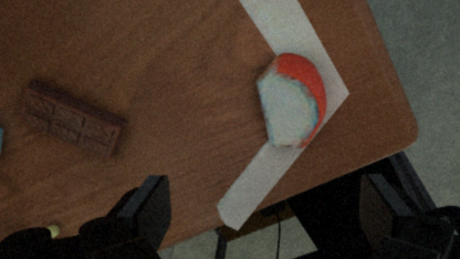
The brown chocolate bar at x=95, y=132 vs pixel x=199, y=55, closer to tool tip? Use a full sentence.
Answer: In the comparison of the brown chocolate bar at x=95, y=132 and pixel x=199, y=55, the gripper's nearest is pixel x=199, y=55.
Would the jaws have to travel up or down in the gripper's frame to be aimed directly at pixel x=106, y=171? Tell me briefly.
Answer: You'd move down.
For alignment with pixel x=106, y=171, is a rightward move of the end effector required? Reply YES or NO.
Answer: NO.
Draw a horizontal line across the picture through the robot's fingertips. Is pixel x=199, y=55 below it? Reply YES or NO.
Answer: NO.
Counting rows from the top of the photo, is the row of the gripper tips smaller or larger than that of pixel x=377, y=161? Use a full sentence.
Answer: The row number is larger for the gripper tips.
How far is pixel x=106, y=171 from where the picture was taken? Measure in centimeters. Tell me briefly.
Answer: Measured from the camera, pixel x=106, y=171 is 28.3cm away.
